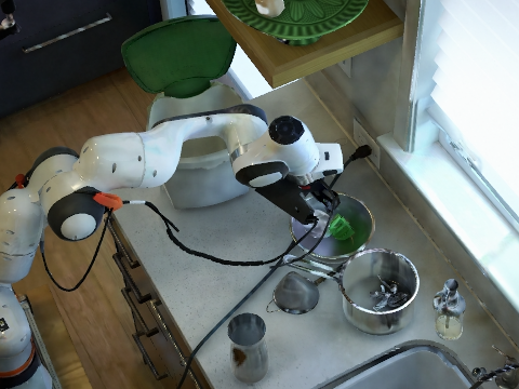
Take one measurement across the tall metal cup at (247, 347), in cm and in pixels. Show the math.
Actual size ≈ 8.0 cm
Edges: (230, 349), (268, 346)
Size in the image = √((268 - 230)² + (349 - 346)²) = 38 px
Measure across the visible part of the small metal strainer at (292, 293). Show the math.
Actual size ≈ 10.3 cm
Edges: (275, 286), (317, 303)
Size in the image = √((317 - 275)² + (303 - 286)²) = 45 px
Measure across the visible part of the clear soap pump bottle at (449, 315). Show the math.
Actual size ≈ 6.2 cm
Edges: (434, 315), (463, 315)
Size in the image = 463 - 434 = 29 px
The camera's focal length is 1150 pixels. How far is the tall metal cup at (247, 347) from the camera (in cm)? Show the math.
Distance = focal length × actual size / size in the image = 1150 × 8.0 / 38 = 242.1 cm
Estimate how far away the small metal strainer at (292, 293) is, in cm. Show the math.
Distance = focal length × actual size / size in the image = 1150 × 10.3 / 45 = 263.2 cm
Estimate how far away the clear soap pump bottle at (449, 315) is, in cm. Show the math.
Distance = focal length × actual size / size in the image = 1150 × 6.2 / 29 = 245.9 cm
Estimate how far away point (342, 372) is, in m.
2.50
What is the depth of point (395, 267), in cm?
259.9
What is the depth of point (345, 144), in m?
2.89
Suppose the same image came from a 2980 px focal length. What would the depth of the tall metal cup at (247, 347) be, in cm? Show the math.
Distance = focal length × actual size / size in the image = 2980 × 8.0 / 38 = 627.4 cm
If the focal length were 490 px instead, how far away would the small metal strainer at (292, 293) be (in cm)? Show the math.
Distance = focal length × actual size / size in the image = 490 × 10.3 / 45 = 112.2 cm
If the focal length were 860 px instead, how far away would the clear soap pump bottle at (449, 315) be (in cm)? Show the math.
Distance = focal length × actual size / size in the image = 860 × 6.2 / 29 = 183.9 cm
